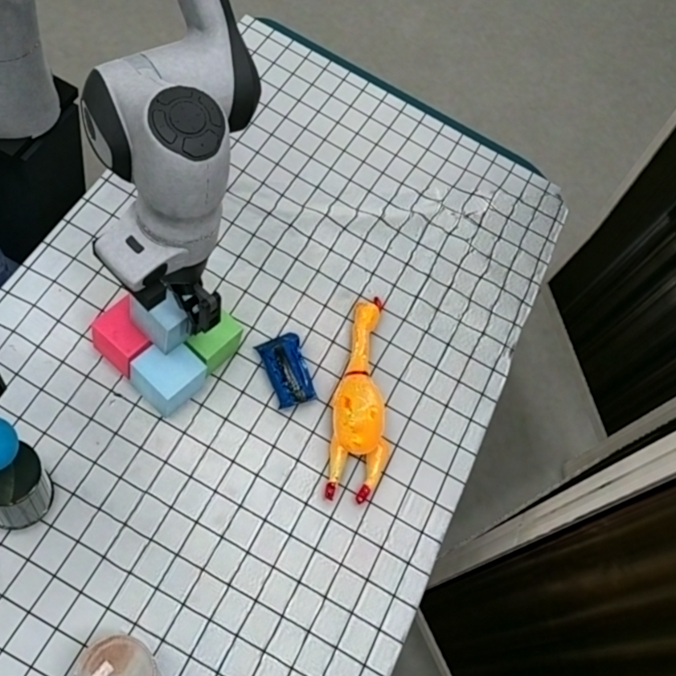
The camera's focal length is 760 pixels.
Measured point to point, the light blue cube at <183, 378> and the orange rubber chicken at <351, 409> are 22.7 centimetres apart.
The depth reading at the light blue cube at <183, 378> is 96.7 centimetres.
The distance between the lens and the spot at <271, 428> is 104.0 centimetres.
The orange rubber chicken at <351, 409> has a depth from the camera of 101.4 centimetres.
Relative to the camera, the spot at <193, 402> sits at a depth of 102.9 centimetres.
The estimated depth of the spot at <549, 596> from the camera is 108.1 centimetres.
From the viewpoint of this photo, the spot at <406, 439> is 108.5 centimetres away.
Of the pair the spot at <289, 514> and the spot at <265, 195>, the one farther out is the spot at <265, 195>.
